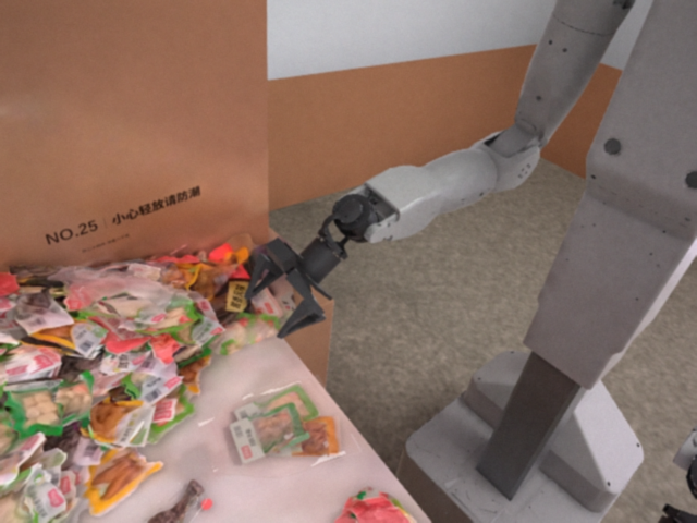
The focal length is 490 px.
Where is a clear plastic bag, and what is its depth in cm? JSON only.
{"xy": [285, 450], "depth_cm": 82.9}
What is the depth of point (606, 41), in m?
0.833
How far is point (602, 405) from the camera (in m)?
1.383
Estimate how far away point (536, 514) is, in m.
1.326
